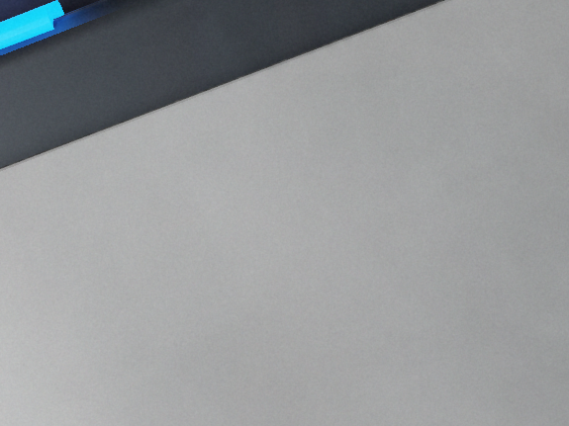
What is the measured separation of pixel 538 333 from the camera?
0.934 ft

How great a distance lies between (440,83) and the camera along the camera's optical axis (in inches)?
10.60

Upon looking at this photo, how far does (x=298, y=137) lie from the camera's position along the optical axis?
26.9cm

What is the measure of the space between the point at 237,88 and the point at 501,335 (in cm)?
9.1

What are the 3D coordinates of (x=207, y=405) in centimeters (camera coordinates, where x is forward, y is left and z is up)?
(28.1, 1.9, -4.9)

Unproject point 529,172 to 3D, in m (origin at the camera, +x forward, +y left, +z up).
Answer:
(0.276, -0.059, 0.010)

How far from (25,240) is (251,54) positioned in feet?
0.231

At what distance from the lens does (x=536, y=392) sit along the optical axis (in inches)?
11.34

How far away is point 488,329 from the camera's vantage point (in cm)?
28.3

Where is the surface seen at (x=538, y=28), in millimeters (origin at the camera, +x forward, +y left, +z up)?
(269, -59, 43)

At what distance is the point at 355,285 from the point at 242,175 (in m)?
0.039

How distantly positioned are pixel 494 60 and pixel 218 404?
0.353 ft

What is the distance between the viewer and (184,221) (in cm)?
27.0

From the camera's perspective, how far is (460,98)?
0.270m

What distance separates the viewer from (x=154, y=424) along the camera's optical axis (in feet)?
0.921

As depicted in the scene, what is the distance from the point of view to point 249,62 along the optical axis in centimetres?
26.6

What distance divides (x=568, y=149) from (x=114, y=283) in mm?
114

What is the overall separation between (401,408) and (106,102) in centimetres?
10.7
